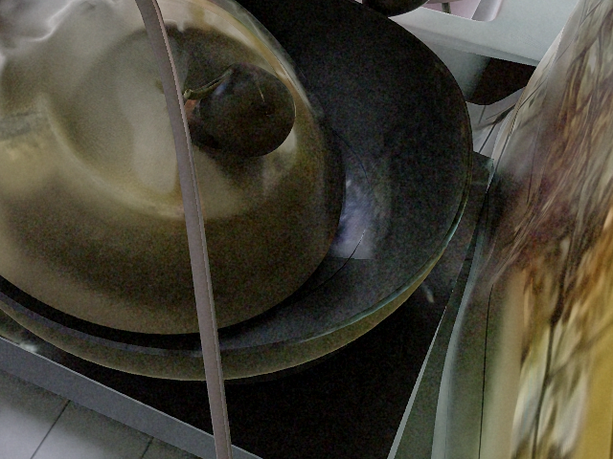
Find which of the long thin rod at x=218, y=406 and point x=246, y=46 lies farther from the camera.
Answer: Point x=246, y=46.
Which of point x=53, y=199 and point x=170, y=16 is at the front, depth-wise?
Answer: Point x=53, y=199.
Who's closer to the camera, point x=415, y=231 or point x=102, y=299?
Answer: Point x=102, y=299.
